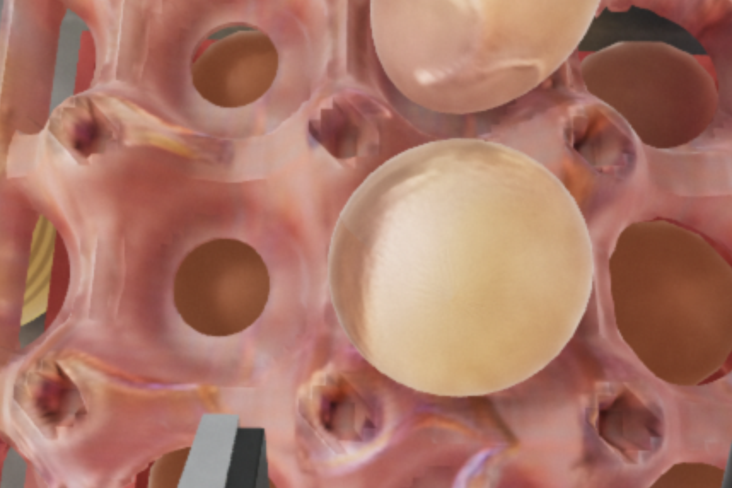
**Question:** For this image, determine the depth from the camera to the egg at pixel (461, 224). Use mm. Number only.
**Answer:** 117

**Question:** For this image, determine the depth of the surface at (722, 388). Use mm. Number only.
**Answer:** 160

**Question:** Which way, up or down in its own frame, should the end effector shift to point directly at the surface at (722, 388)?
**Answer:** down

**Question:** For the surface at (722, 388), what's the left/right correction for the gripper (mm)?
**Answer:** right: 54

